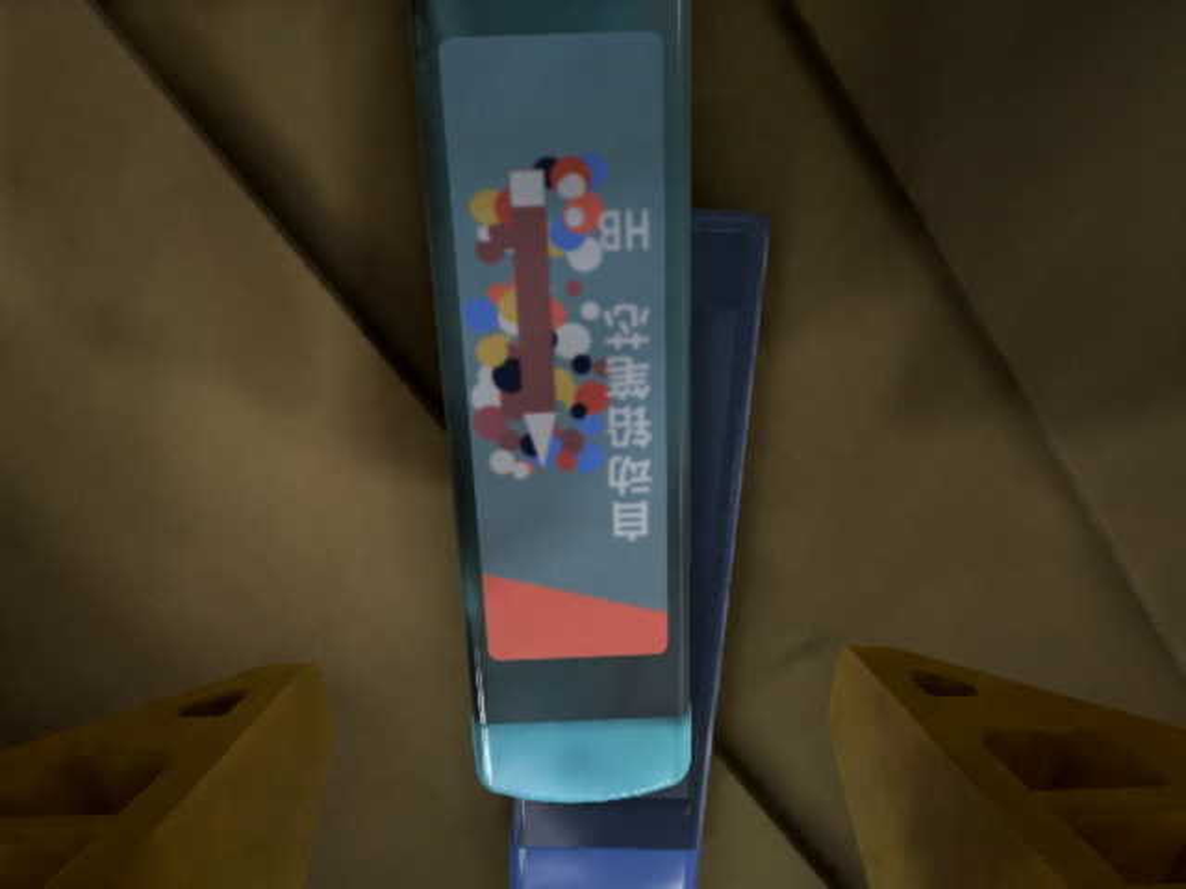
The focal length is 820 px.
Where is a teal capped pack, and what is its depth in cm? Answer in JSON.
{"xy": [562, 593], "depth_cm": 10.8}
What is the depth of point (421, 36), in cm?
8.8
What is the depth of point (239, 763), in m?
0.08
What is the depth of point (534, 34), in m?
0.09
